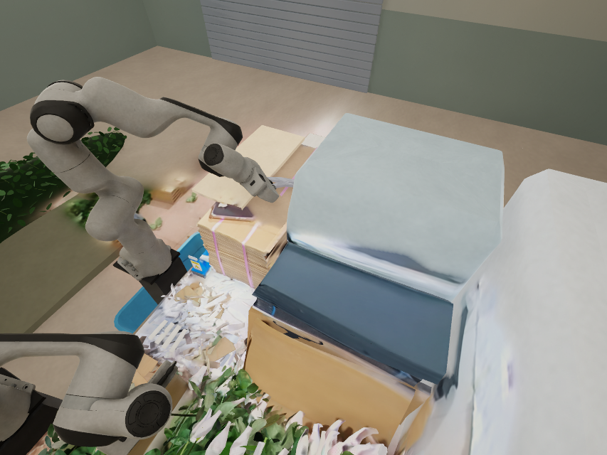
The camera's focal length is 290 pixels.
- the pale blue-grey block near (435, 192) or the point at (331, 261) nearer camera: The pale blue-grey block near (435, 192)
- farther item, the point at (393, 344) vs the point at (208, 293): The point at (208, 293)
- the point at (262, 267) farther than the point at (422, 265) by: 243 mm
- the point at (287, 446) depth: 796 mm
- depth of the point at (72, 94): 744 mm
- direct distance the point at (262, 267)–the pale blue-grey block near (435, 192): 615 mm
